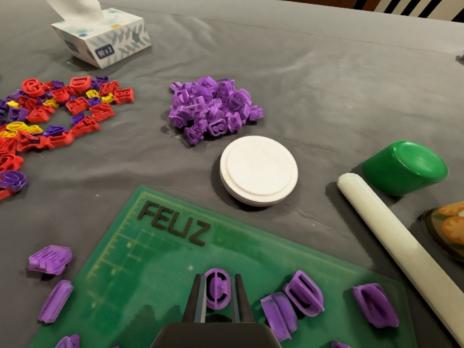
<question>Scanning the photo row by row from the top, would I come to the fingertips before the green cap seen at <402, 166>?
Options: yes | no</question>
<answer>no</answer>
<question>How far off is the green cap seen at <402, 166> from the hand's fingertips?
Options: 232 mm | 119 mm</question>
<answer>232 mm</answer>
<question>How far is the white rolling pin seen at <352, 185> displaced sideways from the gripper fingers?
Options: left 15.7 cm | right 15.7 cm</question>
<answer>right 15.7 cm</answer>
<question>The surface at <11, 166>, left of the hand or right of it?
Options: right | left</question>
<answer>left</answer>
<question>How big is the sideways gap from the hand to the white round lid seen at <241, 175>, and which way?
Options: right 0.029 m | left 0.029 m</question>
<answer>right 0.029 m</answer>
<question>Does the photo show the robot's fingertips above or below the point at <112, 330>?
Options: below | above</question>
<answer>above</answer>
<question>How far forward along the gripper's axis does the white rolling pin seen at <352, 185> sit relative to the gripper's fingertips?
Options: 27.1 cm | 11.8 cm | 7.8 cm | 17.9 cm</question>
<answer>7.8 cm</answer>
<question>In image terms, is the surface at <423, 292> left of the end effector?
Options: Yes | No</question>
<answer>No</answer>
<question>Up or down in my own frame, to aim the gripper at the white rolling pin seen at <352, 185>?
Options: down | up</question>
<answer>up</answer>
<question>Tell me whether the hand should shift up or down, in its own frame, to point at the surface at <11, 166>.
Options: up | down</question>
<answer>up</answer>
